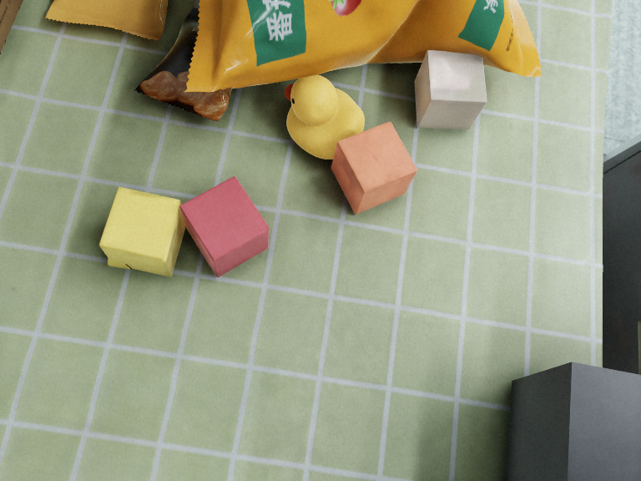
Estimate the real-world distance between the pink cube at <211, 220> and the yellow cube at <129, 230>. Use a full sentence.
Measured in 3D, the distance from the pink cube at <211, 220> to the yellow cube at <129, 230> is 0.043 m.
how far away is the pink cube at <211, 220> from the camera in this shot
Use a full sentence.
Along the camera's viewing axis, the pink cube at <211, 220> is 0.344 m out.
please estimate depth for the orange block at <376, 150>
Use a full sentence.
The orange block at <376, 150> is at a depth of 0.367 m.
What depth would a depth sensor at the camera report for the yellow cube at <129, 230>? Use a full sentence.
In camera coordinates, the yellow cube at <129, 230> has a depth of 0.338 m.
